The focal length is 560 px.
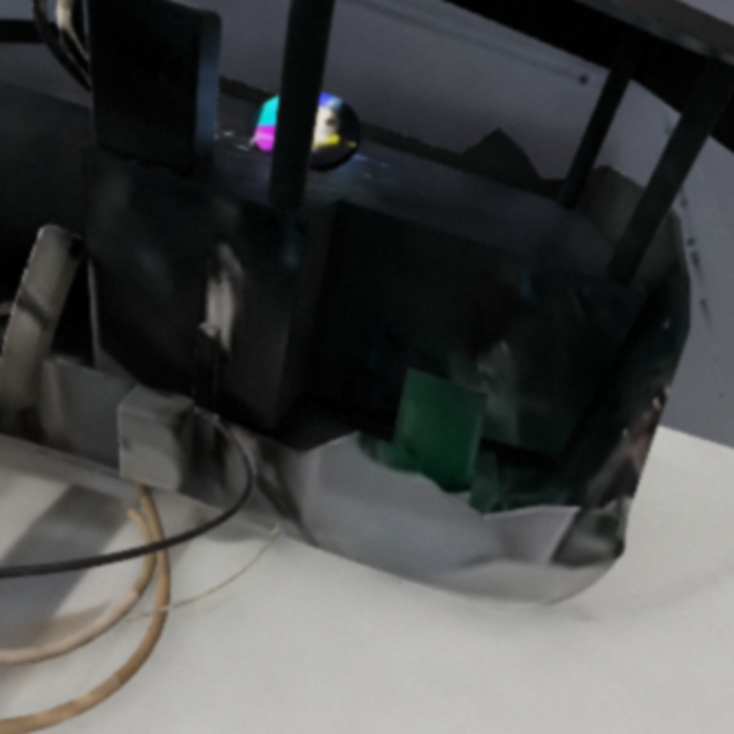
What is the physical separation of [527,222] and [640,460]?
4.26 inches

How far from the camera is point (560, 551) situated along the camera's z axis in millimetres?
165

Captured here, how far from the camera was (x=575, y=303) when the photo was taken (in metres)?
0.193

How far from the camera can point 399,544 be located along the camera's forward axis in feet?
0.585

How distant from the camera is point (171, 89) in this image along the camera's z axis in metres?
0.155

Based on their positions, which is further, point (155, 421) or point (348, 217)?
point (348, 217)

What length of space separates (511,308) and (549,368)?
27 millimetres

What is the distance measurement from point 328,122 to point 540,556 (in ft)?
0.557

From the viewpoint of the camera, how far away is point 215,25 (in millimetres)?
160

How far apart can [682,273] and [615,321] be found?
0.026 meters

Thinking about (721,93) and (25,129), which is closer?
(721,93)

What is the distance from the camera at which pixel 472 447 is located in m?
0.173

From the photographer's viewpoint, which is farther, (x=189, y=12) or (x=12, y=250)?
(x=12, y=250)

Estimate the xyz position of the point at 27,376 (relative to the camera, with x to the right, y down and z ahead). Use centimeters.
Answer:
(-10.5, 0.5, 18.3)

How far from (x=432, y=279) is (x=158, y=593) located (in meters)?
0.130

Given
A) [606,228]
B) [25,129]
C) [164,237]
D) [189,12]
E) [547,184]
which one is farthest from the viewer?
[547,184]

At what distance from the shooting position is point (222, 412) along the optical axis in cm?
19.2

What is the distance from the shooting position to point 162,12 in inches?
5.85

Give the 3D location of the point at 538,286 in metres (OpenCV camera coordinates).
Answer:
(0.058, -0.026, 0.191)

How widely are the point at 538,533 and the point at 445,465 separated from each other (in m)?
0.036

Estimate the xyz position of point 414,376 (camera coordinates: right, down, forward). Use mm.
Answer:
(15, 4, 176)

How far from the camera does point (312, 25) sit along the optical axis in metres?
0.143

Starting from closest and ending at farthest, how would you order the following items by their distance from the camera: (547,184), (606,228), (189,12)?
(189,12) → (606,228) → (547,184)
